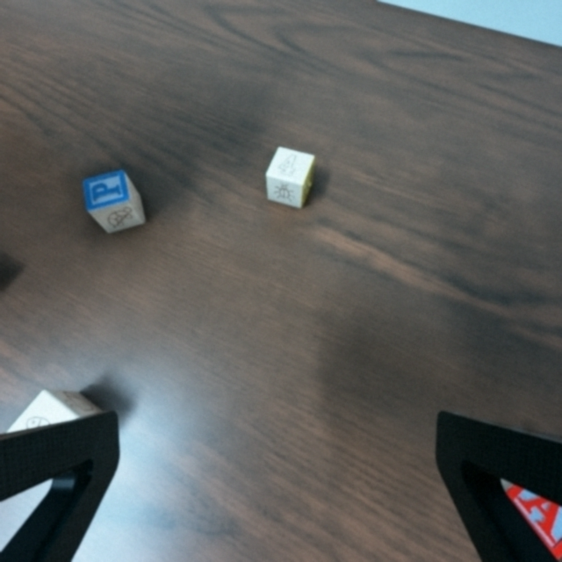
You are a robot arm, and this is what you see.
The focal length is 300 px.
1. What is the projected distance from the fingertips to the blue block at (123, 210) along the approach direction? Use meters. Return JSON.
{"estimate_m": 0.154}
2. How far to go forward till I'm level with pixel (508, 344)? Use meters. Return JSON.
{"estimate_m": 0.123}
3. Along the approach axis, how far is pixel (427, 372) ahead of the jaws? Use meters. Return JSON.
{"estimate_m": 0.115}
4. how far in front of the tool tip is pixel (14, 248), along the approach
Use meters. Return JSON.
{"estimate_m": 0.163}
